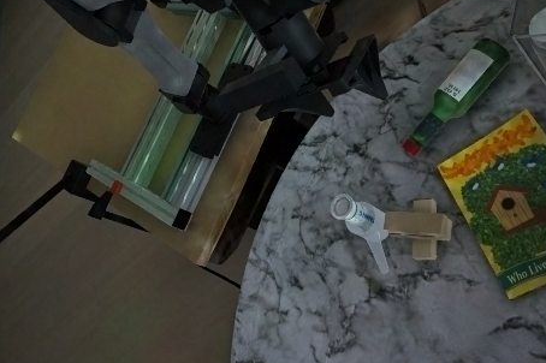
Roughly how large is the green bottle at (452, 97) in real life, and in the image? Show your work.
True size ≈ 16.3 cm
Endpoints: (414, 142), (500, 43)
Size in pixels = √((500 − 414)² + (142 − 43)²) = 131 px
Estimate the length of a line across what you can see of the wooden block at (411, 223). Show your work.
True size ≈ 7.8 cm
Endpoints: (383, 222), (447, 225)
Size in pixels = √((447 − 383)² + (225 − 222)²) = 64 px
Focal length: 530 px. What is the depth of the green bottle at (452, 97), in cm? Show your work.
Distance from the camera = focal length × true size / size in pixels = 530 × 16.3 / 131 = 65.9 cm
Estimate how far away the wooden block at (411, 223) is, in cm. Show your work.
Distance from the camera = focal length × true size / size in pixels = 530 × 7.8 / 64 = 64.6 cm
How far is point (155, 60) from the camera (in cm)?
80.8
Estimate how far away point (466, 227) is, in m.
0.659
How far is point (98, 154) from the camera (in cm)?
140.0
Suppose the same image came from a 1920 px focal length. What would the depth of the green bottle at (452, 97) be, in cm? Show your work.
Distance from the camera = focal length × true size / size in pixels = 1920 × 16.3 / 131 = 238.9 cm
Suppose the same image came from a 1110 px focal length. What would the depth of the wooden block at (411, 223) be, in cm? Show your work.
Distance from the camera = focal length × true size / size in pixels = 1110 × 7.8 / 64 = 135.3 cm
